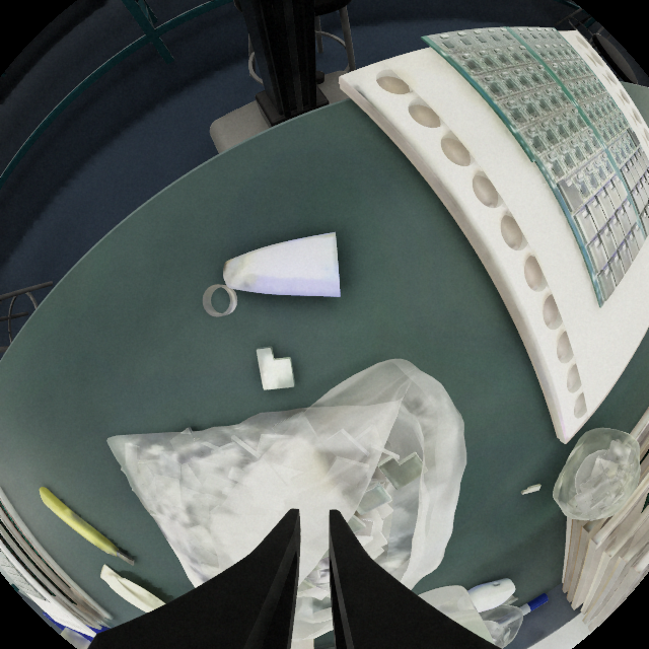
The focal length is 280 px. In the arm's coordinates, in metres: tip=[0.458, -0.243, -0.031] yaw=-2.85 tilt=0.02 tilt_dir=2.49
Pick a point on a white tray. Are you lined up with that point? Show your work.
White tray: at (490, 209)
Where the gripper would land: (316, 471)
Error right in the image ≈ 0.093 m
Error up in the image ≈ 0.122 m
Image right, in the arm's axes = (cos(yaw), sin(yaw)) = (cos(-2.85), sin(-2.85)) = (-0.958, -0.287)
Image up, in the arm's axes = (-sin(yaw), cos(yaw)) = (0.287, -0.958)
Move = error right × image right + error up × image up = 0.093 × (-0.958, -0.287) + 0.122 × (0.287, -0.958) = (-0.054, -0.144) m
Target = tip + move = (0.458, -0.243) + (-0.054, -0.144) = (0.404, -0.387) m
Length of the move = √((-0.054)² + (-0.144)²) = 0.154 m
Lined up (within 0.02 m)? 0.154 ≥ 0.02, so no
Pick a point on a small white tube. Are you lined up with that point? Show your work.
Small white tube: at (317, 257)
Where the gripper would land: (316, 471)
Error right in the image ≈ 0.001 m
Error up in the image ≈ 0.091 m
Image right, in the arm's axes = (cos(yaw), sin(yaw)) = (cos(-2.85), sin(-2.85)) = (-0.958, -0.287)
Image up, in the arm's axes = (-sin(yaw), cos(yaw)) = (0.287, -0.958)
Move = error right × image right + error up × image up = 0.001 × (-0.958, -0.287) + 0.091 × (0.287, -0.958) = (0.025, -0.087) m
Target = tip + move = (0.458, -0.243) + (0.025, -0.087) = (0.483, -0.330) m
Length of the move = √(0.025² + (-0.087)²) = 0.091 m
Lined up (within 0.02 m)? 0.091 ≥ 0.02, so no
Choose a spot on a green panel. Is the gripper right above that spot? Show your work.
Green panel: at (489, 57)
Where the gripper would land: (316, 471)
Error right in the image ≈ 0.119 m
Error up in the image ≈ 0.246 m
Image right, in the arm's axes = (cos(yaw), sin(yaw)) = (cos(-2.85), sin(-2.85)) = (-0.958, -0.287)
Image up, in the arm's axes = (-sin(yaw), cos(yaw)) = (0.287, -0.958)
Move = error right × image right + error up × image up = 0.119 × (-0.958, -0.287) + 0.246 × (0.287, -0.958) = (-0.043, -0.270) m
Target = tip + move = (0.458, -0.243) + (-0.043, -0.270) = (0.415, -0.513) m
Length of the move = √((-0.043)² + (-0.270)²) = 0.273 m
Lined up (within 0.02 m)? 0.273 ≥ 0.02, so no
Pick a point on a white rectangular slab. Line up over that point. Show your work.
White rectangular slab: at (598, 369)
Where the gripper would land: (316, 471)
Error right in the image ≈ 0.204 m
Error up in the image ≈ 0.028 m
Image right, in the arm's axes = (cos(yaw), sin(yaw)) = (cos(-2.85), sin(-2.85)) = (-0.958, -0.287)
Image up, in the arm's axes = (-sin(yaw), cos(yaw)) = (0.287, -0.958)
Move = error right × image right + error up × image up = 0.204 × (-0.958, -0.287) + 0.028 × (0.287, -0.958) = (-0.187, -0.085) m
Target = tip + move = (0.458, -0.243) + (-0.187, -0.085) = (0.271, -0.328) m
Length of the move = √((-0.187)² + (-0.085)²) = 0.205 m
Lined up before the move (within 0.02 m)? 0.205 ≥ 0.02, so no
